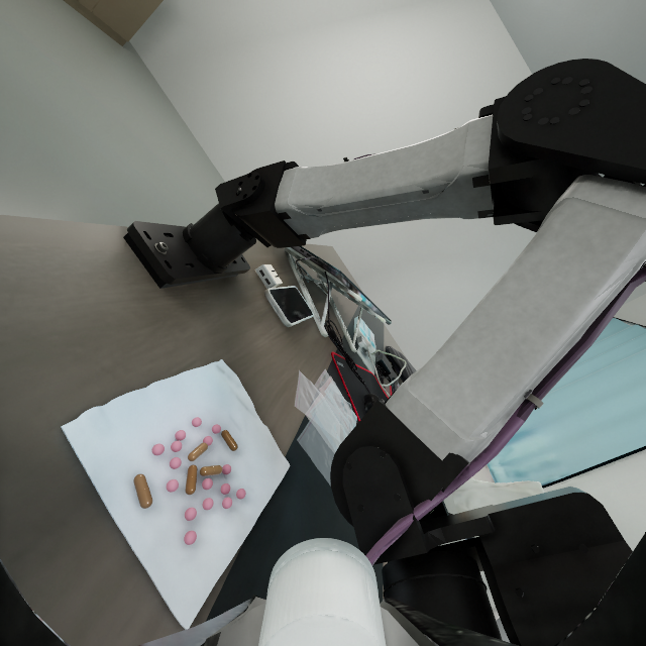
1. Next: depth of the empty zip bag at (332, 426) minus depth of the spot at (436, 642).
A: 81 centimetres
B: 43 centimetres
C: 23 centimetres
D: 12 centimetres
B: 43 centimetres
2. how much deeper in the frame is the white napkin at (134, 420) than the spot at (84, 641)
A: 8 centimetres
B: 14 centimetres
A: 8 centimetres
3. What's the camera's distance to the spot at (509, 421)?
A: 27 centimetres
B: 18 centimetres
C: 39 centimetres
D: 13 centimetres
B: 18 centimetres
